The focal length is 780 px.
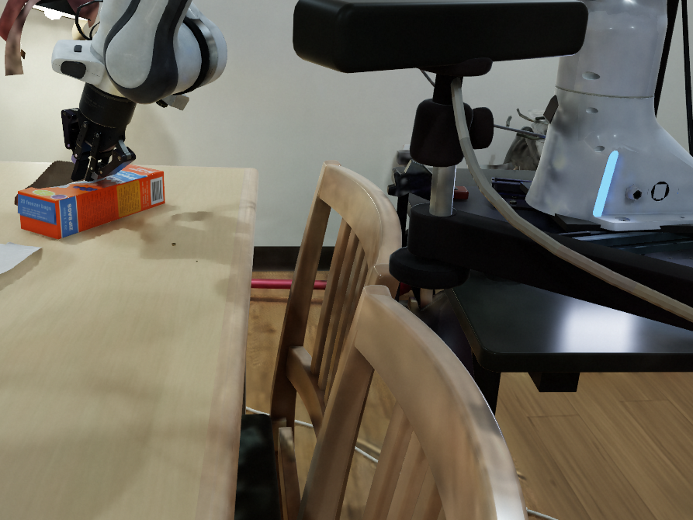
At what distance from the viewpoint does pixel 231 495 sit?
0.617 m

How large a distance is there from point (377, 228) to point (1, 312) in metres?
0.438

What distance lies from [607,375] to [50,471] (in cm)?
204.6

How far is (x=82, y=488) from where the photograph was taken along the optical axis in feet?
1.989

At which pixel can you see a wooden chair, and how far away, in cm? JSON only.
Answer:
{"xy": [475, 466], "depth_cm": 48.5}

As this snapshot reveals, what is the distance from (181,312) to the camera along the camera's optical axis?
90.2 cm

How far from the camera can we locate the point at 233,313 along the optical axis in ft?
2.976

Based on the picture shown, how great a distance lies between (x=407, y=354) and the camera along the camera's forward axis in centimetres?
64.4

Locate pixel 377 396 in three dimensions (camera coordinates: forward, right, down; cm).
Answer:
(220.6, 8.8, 38.5)

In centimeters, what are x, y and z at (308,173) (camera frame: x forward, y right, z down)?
(291.1, -14.2, -32.4)

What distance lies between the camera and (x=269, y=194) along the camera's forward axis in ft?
9.585

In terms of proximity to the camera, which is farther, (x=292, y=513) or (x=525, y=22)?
(x=292, y=513)

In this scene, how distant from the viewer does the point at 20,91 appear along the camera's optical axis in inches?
105.13

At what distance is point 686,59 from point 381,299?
0.514 metres

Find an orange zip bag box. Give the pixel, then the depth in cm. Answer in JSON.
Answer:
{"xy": [52, 213], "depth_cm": 108.7}

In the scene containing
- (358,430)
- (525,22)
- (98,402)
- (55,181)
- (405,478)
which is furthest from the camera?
(55,181)

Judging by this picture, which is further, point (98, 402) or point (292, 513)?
point (292, 513)

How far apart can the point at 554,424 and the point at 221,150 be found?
4.955ft

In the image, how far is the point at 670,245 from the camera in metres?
0.882
